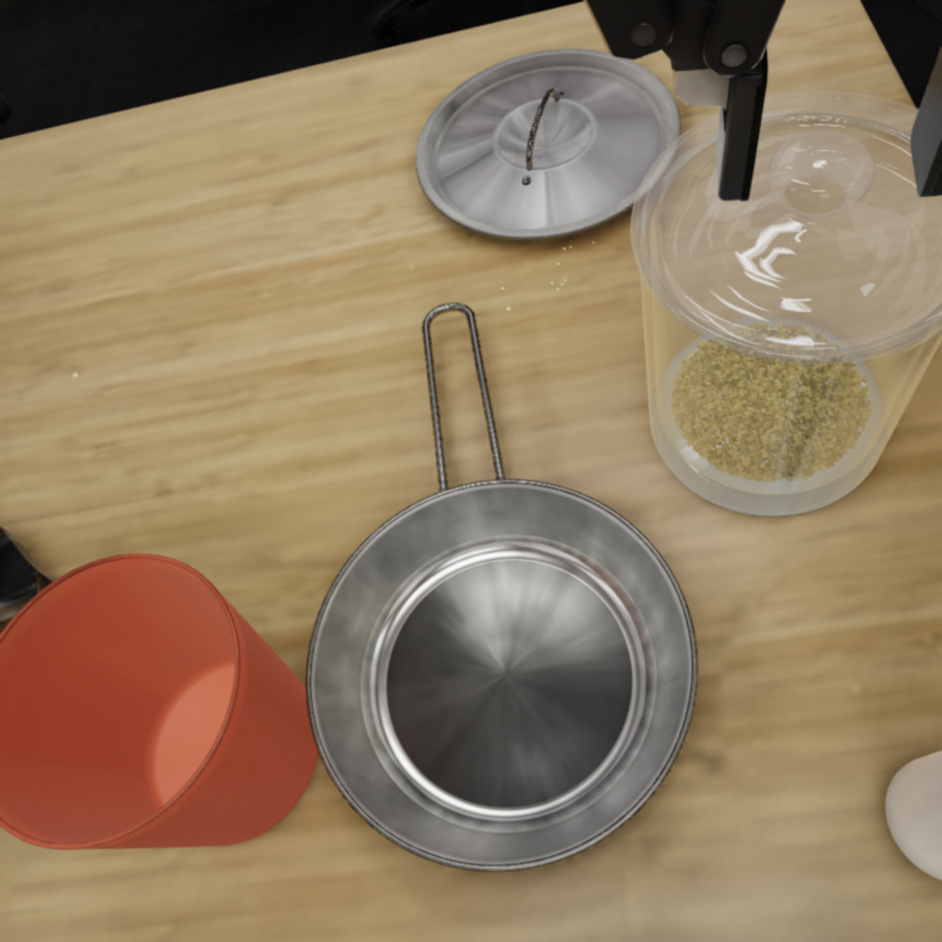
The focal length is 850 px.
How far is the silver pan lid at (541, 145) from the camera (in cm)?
38.1
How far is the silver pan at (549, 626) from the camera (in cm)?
27.2
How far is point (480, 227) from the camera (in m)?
0.370
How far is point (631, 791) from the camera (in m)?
0.240
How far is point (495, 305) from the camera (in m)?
0.358
